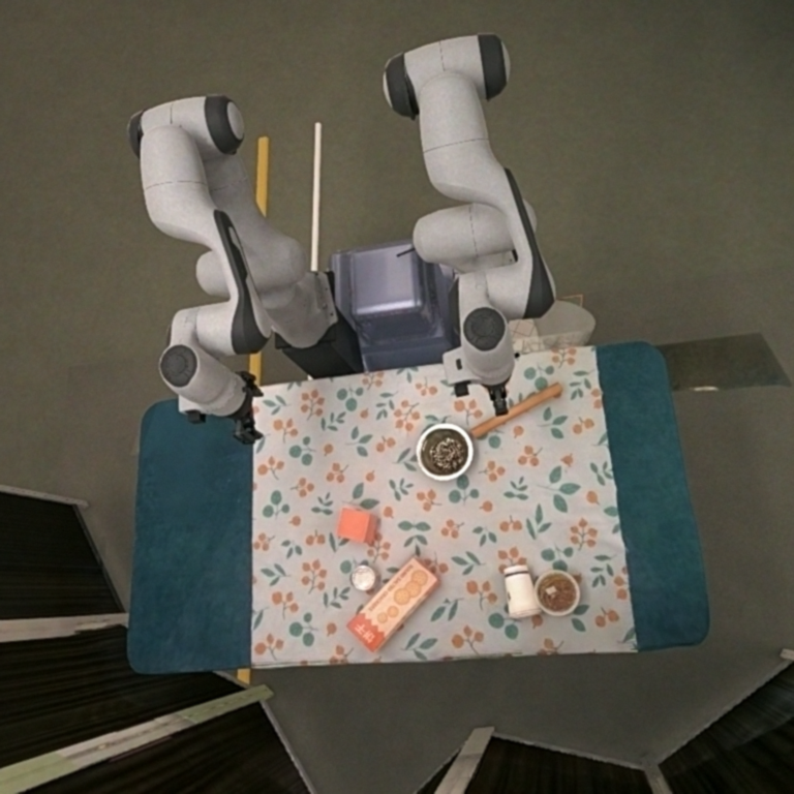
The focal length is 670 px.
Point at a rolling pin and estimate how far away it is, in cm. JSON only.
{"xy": [521, 406], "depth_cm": 159.8}
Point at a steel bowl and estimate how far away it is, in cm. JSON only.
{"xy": [439, 431], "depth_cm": 161.9}
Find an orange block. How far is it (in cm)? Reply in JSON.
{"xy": [358, 521], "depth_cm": 156.4}
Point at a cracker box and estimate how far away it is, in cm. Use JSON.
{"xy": [392, 602], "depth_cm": 151.3}
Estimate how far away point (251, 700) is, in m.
2.12
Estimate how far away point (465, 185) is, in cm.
108.9
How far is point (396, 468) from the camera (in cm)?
165.2
